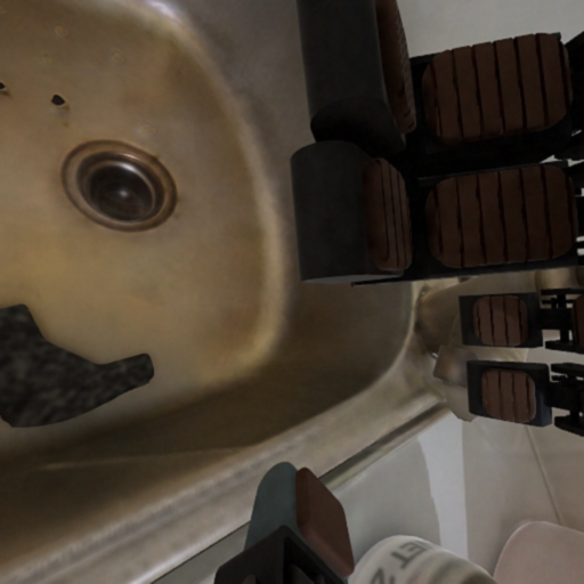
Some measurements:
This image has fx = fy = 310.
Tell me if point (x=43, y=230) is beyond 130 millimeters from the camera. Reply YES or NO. YES
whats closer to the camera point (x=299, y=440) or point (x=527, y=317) point (x=527, y=317)
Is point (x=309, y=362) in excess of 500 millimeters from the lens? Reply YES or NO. NO
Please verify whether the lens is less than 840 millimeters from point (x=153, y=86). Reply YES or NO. YES
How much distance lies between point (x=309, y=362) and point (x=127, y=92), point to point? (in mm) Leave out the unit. 388
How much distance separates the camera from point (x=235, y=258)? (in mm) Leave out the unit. 390
